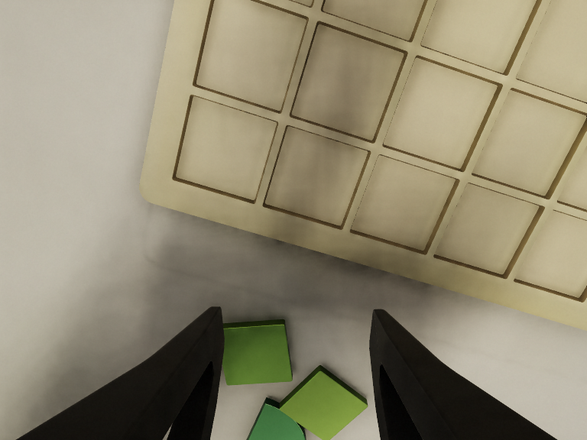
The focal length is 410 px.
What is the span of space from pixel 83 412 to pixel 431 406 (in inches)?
2.13

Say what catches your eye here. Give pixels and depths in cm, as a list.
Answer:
- green square (251, 343): 15.4 cm

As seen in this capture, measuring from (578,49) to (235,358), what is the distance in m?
0.149

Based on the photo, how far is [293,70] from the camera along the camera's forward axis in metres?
0.118

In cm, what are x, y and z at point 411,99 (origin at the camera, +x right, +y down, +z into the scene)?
(3.5, -3.6, 12.2)

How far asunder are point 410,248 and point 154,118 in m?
0.091

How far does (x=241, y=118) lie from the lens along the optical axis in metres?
0.125

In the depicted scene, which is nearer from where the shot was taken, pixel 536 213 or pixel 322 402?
pixel 536 213

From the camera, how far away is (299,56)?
4.58 inches

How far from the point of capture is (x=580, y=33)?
115 millimetres

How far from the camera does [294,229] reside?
134 millimetres

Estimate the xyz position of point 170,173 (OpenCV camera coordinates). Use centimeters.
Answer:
(-3.8, -1.5, 12.8)

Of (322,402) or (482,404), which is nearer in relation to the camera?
(482,404)

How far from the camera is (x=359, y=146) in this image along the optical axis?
0.125 metres

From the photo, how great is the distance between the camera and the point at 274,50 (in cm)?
11.8

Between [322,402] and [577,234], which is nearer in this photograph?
[577,234]

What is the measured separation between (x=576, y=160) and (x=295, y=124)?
3.39 inches

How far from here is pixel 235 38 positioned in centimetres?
11.7
